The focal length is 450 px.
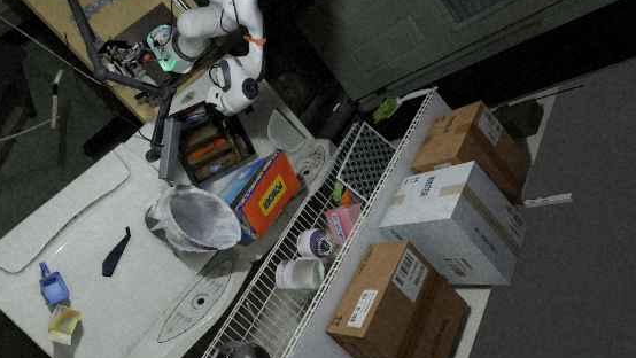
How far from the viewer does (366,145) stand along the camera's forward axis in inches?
71.98

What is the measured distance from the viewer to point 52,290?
52.33 inches

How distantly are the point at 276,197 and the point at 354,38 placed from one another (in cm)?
180.2

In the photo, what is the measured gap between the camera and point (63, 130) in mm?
2283

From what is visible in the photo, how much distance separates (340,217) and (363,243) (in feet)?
1.231

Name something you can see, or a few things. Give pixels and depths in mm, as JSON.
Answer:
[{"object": "large white bottle", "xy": [294, 277], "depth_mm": 1425}, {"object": "box", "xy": [479, 241], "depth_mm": 1184}, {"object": "bin", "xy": [201, 218], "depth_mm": 1603}]

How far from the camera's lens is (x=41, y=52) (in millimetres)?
2281

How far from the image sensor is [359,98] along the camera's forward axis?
11.295 feet

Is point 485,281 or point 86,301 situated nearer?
point 485,281

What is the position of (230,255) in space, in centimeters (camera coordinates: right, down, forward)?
(-34.6, 29.3, 169.5)

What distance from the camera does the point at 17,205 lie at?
81.91 inches

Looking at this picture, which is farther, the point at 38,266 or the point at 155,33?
the point at 155,33

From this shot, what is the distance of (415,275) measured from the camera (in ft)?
3.832

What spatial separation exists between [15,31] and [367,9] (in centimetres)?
203.3

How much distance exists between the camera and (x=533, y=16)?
2.439 meters

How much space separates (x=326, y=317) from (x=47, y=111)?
199.0 centimetres

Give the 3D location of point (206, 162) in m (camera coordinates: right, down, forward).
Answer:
(-0.458, -0.068, 1.755)
